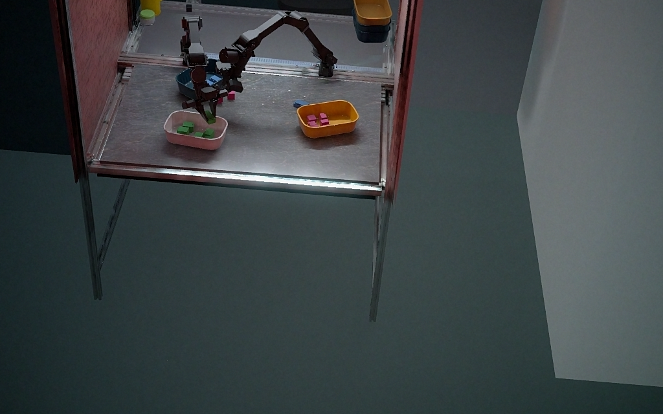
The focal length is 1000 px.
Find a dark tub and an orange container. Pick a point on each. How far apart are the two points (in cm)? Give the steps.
Dark tub: pixel (375, 30), depth ~ 465.7 cm
Orange container: pixel (339, 113), depth ~ 426.2 cm
Difference across the image ~ 45.8 cm
Depth difference = 465.7 - 426.2 = 39.5 cm
Total distance = sqrt(difference across the image**2 + depth difference**2) = sqrt(45.8**2 + 39.5**2) = 60.5 cm
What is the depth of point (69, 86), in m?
3.66
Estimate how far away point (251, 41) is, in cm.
407.0
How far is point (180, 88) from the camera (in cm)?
428.5
